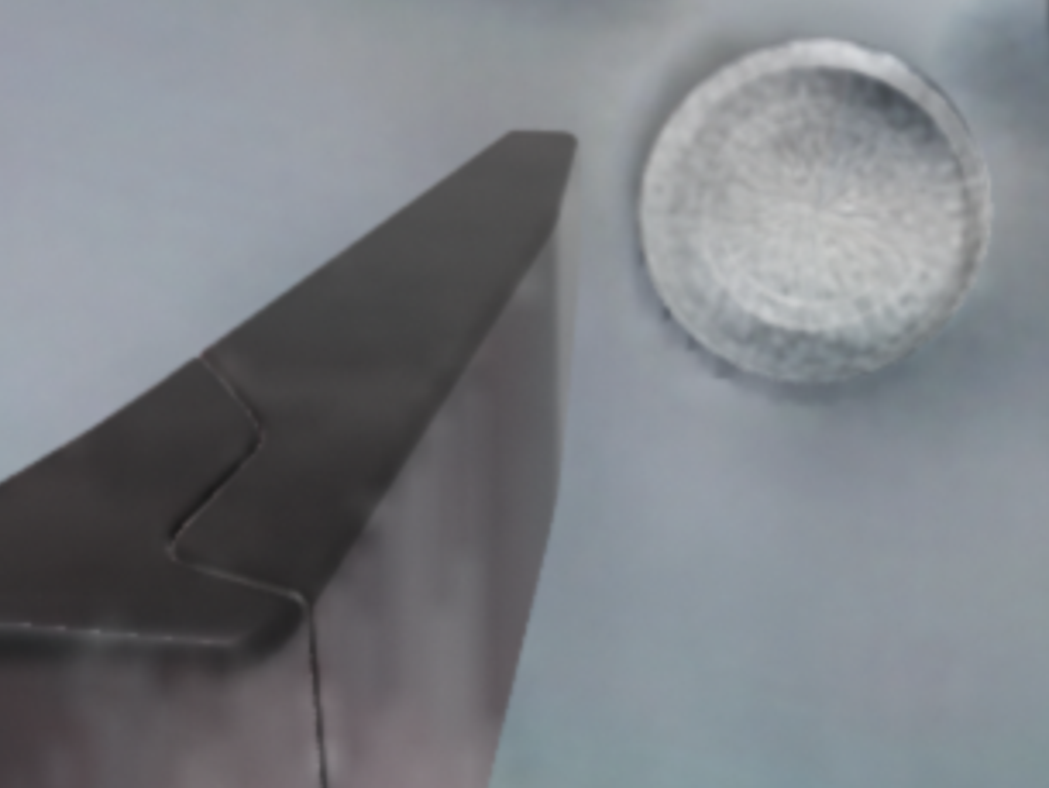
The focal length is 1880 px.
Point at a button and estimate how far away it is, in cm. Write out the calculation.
Location: (851, 211)
Edges: (689, 333), (938, 84)
Size in the image = √((938 - 689)² + (333 - 84)²) = 352 px
Actual size ≈ 2.5 cm
Depth = focal length × actual size / size in the image = 1880 × 2.5 / 352 = 13.4 cm
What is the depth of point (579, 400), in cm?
13.8
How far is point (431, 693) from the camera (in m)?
0.078
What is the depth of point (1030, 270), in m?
0.137
